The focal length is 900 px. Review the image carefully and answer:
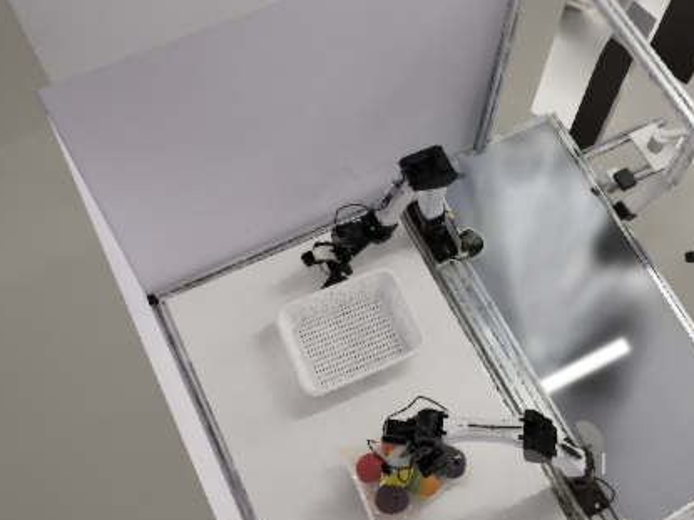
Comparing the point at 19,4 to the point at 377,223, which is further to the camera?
the point at 19,4

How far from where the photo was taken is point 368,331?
2495 mm

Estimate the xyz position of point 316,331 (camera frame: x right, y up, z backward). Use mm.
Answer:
(-82, -197, -2496)

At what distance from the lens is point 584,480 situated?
2193 mm

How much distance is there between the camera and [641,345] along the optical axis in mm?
2486

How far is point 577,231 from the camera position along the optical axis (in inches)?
103.72

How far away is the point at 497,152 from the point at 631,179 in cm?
41.1

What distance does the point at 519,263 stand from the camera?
102.06 inches

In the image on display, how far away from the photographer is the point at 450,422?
2.003 m

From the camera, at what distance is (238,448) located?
2.377 meters

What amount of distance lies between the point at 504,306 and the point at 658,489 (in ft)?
2.074

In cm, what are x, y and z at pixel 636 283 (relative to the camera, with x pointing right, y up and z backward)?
(83.7, -6.9, -256.4)

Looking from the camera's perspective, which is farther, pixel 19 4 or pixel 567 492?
pixel 19 4

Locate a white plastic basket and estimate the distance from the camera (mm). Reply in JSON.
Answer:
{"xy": [382, 293], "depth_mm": 2538}

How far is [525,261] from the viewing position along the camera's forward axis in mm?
2595

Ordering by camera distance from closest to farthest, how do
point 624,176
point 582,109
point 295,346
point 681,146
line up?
point 681,146 < point 295,346 < point 624,176 < point 582,109

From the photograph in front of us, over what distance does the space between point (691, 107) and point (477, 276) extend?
982 mm

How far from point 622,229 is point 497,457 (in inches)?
30.88
